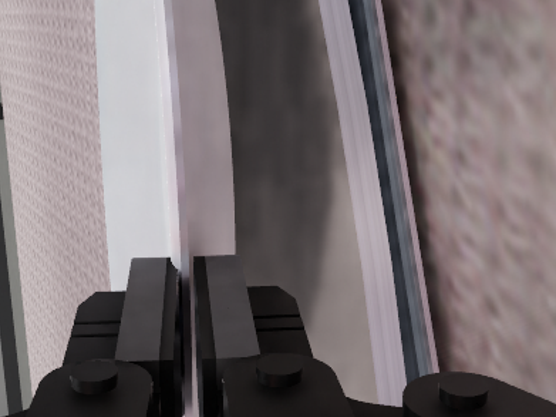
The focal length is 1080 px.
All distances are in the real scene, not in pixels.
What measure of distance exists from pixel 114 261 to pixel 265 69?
109 millimetres

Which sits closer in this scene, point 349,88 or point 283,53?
point 349,88

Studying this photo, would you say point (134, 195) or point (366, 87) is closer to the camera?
point (366, 87)

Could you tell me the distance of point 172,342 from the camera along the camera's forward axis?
0.410ft

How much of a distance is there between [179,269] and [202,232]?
0.02 meters

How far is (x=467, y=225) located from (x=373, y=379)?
2.9 centimetres

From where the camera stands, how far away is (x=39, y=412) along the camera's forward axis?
0.11 metres

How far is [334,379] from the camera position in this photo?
11.4 centimetres

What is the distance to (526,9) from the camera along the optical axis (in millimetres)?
154

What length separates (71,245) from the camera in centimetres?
46.7

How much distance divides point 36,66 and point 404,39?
33.2 centimetres

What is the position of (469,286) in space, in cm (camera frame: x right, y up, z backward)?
(3.1, -1.3, -17.8)

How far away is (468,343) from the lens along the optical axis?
7.10 inches

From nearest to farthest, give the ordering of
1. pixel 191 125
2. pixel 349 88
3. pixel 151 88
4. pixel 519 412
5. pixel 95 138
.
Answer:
1. pixel 519 412
2. pixel 191 125
3. pixel 349 88
4. pixel 151 88
5. pixel 95 138

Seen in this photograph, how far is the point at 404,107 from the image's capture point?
7.44 inches

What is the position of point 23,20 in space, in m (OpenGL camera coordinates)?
(-0.119, 0.088, -0.503)

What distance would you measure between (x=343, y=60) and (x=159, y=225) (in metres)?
0.12

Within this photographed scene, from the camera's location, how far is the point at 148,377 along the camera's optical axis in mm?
114

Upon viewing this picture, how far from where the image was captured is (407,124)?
0.19 meters

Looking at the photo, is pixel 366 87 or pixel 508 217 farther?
pixel 366 87

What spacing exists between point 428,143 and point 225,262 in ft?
0.16

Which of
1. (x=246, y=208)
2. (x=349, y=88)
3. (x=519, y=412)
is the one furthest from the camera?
(x=246, y=208)

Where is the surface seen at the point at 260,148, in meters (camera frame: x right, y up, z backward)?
(-0.004, 0.013, -0.229)
